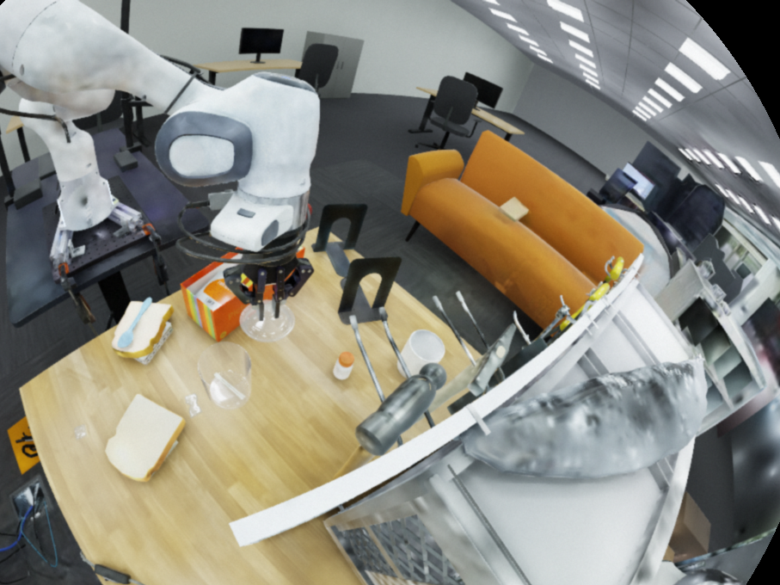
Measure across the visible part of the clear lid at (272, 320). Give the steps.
Real size: about 9.2 cm
Endpoints: (240, 320), (294, 320)
Apparent size = 294 - 240 = 54 px
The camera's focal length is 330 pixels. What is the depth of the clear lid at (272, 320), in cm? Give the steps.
Distance from the camera = focal length * real size / apparent size = 330 * 9.2 / 54 = 56.2 cm
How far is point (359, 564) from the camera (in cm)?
39.5
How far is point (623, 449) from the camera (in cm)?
17.6
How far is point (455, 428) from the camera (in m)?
0.16
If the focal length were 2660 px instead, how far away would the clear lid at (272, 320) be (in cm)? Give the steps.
Distance from the camera = focal length * real size / apparent size = 2660 * 9.2 / 54 = 453.2 cm
